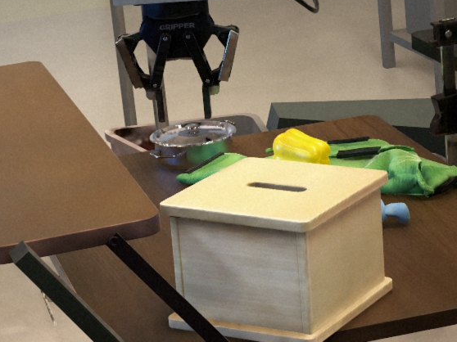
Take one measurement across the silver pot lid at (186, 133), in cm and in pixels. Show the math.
Real size ~ 9.9 cm
Edge pixels: (153, 133), (235, 133)
Size in pixels = 235 - 153 = 82 px
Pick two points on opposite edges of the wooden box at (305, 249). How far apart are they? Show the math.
Real size ~ 18.8 cm
Edge pixels: (173, 249), (383, 249)
Size in pixels = 383 - 173 = 210 px
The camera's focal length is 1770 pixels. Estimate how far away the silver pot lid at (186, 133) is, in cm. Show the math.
Distance = focal length * real size / size in pixels = 1770 * 9.9 / 82 = 213.7 cm
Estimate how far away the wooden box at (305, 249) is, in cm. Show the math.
Distance = focal length * real size / size in pixels = 1770 * 18.8 / 210 = 158.5 cm
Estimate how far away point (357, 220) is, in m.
1.530
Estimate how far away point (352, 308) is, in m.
1.527
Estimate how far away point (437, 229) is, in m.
1.729
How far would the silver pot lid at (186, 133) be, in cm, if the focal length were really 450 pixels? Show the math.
Distance = focal length * real size / size in pixels = 450 * 9.9 / 82 = 54.3 cm
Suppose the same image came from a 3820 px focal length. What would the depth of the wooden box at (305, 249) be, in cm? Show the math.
Distance = focal length * real size / size in pixels = 3820 * 18.8 / 210 = 342.0 cm
